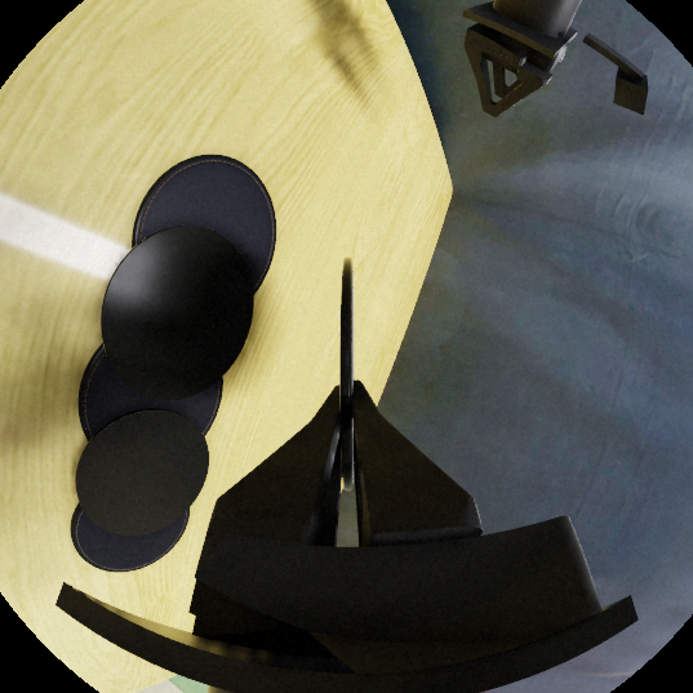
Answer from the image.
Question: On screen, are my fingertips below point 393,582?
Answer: no

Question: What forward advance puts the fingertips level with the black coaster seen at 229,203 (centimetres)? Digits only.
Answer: 10.3

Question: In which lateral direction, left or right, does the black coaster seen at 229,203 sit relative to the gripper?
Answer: left

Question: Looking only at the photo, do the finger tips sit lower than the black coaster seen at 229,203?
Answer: yes

